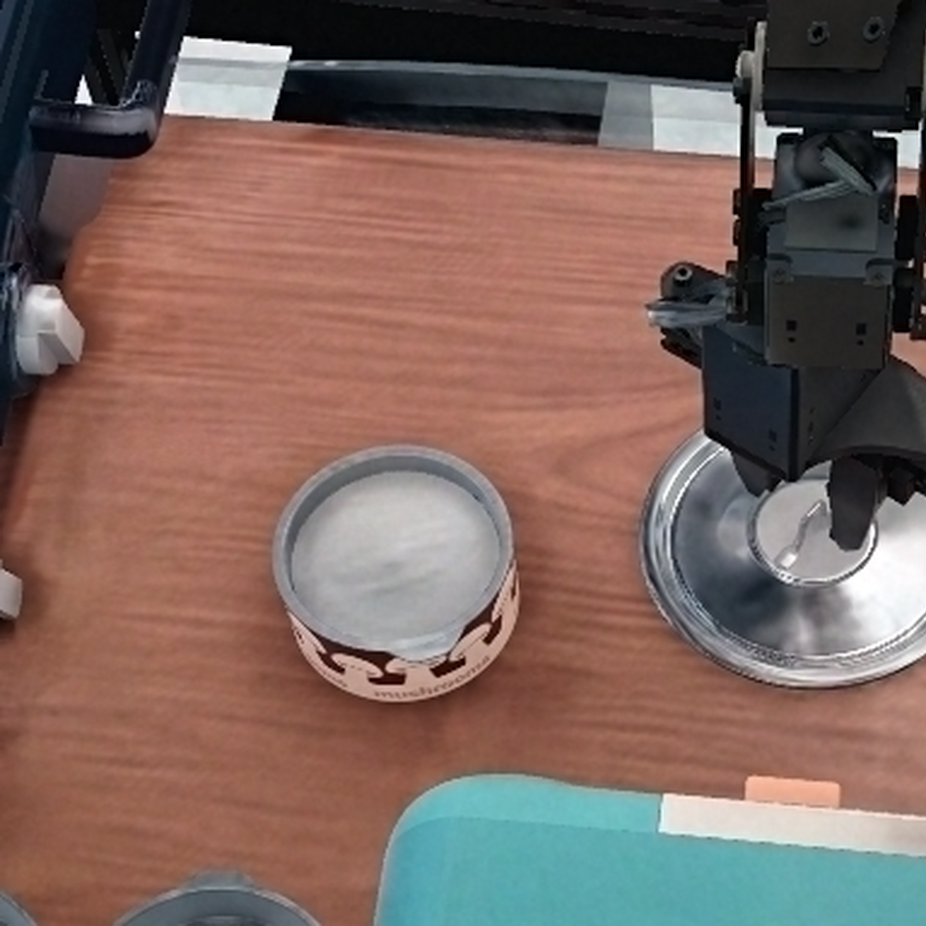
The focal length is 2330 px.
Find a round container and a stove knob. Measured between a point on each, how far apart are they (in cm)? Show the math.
Round container: pixel (360, 579), depth ≈ 64.9 cm
Stove knob: pixel (59, 336), depth ≈ 70.2 cm
Difference across the image ≈ 12.0 cm
Depth difference = 70.2 − 64.9 = 5.3 cm
Distance = √(difference across the image² + depth difference²) = √(12.0² + 5.3²) = 13.1 cm
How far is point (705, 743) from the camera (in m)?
0.643
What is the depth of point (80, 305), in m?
0.739
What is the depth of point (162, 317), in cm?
73.5
